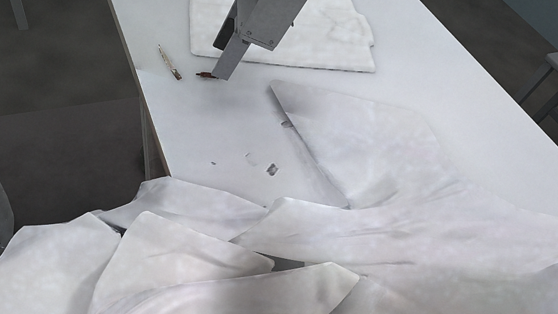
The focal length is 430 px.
Q: The spot at x=289, y=242 is how far from the camera?
1. 0.36 m
2. 0.17 m
A: 1
Q: distance from camera to the spot at x=108, y=19?
1. 0.82 m
2. 1.73 m
A: 2
Q: distance camera the spot at x=430, y=235
1. 0.34 m
2. 0.73 m
3. 0.16 m
4. 0.07 m
A: 1
Q: Please compare the spot at x=236, y=63 and the spot at x=414, y=281 and say which is nearer to the camera.
1. the spot at x=414, y=281
2. the spot at x=236, y=63
A: 1
Q: Looking at this photo, is the spot at x=129, y=303 or the spot at x=35, y=308 farther from where the picture was taken?
1. the spot at x=35, y=308
2. the spot at x=129, y=303
A: 1
Q: Estimate the distance that separates the spot at x=129, y=303 and the spot at x=414, y=281.
1. 0.28 m
2. 0.43 m
3. 0.19 m
A: 3
